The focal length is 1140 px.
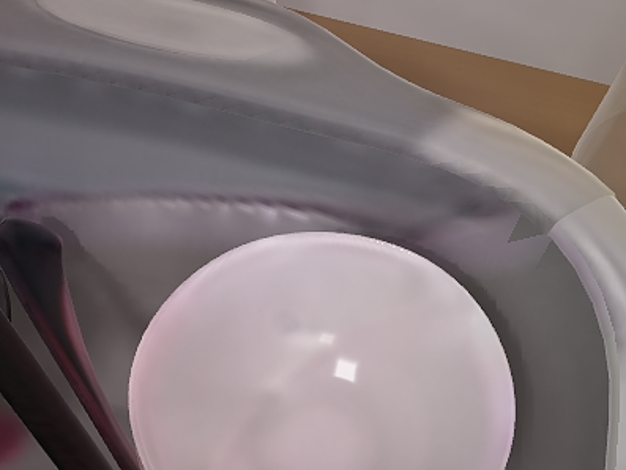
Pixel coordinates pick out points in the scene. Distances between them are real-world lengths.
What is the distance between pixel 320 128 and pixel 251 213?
40 mm

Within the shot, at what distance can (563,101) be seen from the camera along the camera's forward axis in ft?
1.490

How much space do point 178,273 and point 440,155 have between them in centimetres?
9.6

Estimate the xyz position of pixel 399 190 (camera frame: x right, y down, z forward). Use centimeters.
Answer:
(2.3, -1.2, 29.8)

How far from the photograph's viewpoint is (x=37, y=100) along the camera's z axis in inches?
12.15

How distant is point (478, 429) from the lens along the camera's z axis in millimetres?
273

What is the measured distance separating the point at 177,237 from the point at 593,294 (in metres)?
0.123

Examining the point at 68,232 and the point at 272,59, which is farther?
the point at 68,232

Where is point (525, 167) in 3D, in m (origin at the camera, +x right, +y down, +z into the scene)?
(0.052, -0.016, 0.281)

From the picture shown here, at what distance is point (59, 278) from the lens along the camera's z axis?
0.317 m

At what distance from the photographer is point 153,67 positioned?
0.965ft

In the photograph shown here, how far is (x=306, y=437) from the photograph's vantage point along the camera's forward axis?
0.293 metres

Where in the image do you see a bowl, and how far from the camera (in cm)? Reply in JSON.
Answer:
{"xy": [316, 401], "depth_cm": 29.9}

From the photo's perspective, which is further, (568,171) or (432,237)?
(432,237)

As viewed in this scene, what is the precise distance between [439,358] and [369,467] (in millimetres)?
33

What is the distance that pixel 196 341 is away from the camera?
28.6cm

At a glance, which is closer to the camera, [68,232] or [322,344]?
[322,344]

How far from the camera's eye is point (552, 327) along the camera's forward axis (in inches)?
11.21
